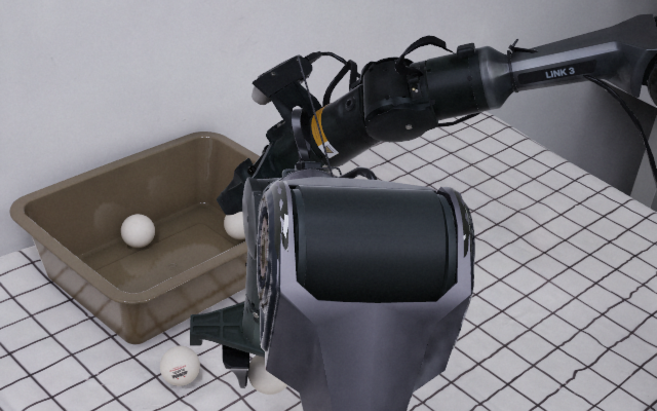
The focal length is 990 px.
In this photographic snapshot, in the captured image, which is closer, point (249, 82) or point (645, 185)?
point (249, 82)

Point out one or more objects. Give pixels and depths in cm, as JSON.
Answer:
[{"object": "white table tennis ball", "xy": [171, 366], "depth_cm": 98.7}]

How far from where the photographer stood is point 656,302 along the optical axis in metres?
1.218

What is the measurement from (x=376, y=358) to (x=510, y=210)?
94.0cm

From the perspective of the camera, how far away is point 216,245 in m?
1.213

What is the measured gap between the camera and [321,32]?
4.362ft

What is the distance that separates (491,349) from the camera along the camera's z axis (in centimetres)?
111.0

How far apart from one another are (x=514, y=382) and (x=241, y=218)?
377 mm

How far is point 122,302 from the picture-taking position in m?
0.972

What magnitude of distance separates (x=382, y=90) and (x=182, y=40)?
37.8cm

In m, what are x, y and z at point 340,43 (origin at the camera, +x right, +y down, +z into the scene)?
(0.016, -0.222, 1.363)

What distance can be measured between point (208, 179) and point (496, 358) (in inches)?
17.03

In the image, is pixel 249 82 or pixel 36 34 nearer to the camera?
pixel 36 34

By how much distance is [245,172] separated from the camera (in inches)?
38.93

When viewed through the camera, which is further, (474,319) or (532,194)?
(532,194)

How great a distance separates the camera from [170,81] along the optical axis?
3.943 ft

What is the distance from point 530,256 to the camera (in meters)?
1.270

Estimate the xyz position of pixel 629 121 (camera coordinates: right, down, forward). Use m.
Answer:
(0.616, -0.171, 2.031)
